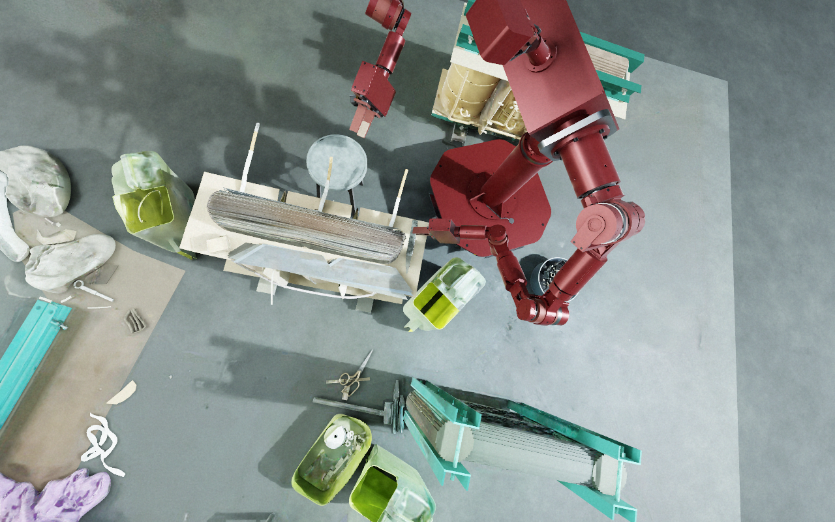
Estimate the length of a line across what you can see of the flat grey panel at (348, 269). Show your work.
True size ~ 51.9 cm
Edges: (251, 254), (404, 279)
Size in pixels = sqrt((404 - 251)**2 + (279 - 254)**2) = 155 px
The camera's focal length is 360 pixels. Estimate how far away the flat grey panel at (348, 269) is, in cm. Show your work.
Distance from the camera = focal length * true size / size in pixels = 360 * 51.9 / 155 = 120.5 cm
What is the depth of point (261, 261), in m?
1.207
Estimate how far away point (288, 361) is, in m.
1.705
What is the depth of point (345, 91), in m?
2.032
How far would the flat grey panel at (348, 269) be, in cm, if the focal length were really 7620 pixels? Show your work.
Distance from the camera = focal length * true size / size in pixels = 7620 * 51.9 / 155 = 2551.5 cm
